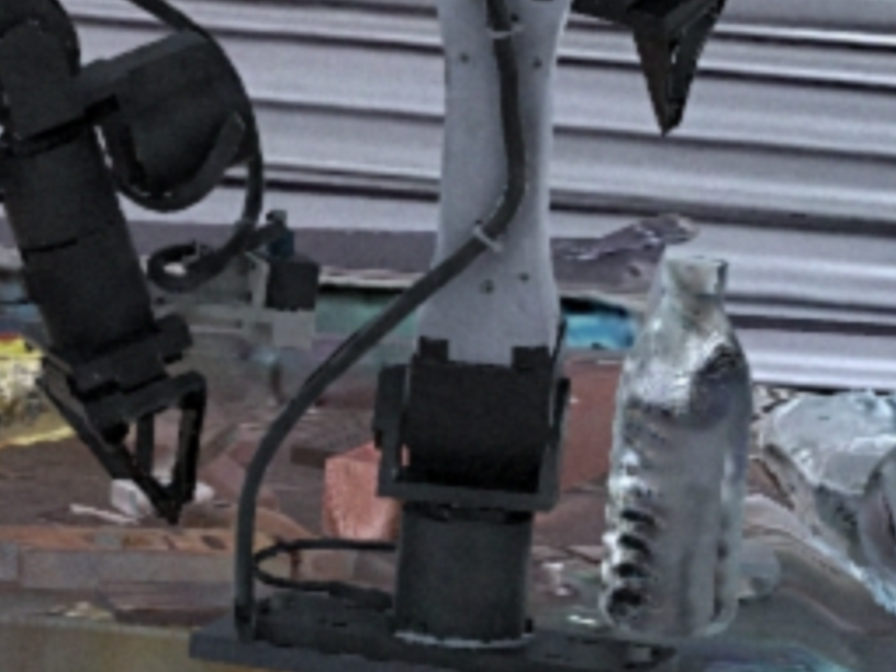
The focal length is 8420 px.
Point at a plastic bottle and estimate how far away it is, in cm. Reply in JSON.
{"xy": [698, 449], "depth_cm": 404.9}
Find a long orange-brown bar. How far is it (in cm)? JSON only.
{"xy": [33, 558], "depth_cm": 409.4}
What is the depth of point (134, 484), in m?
4.30
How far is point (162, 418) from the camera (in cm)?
447.8
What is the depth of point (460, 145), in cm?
385.3
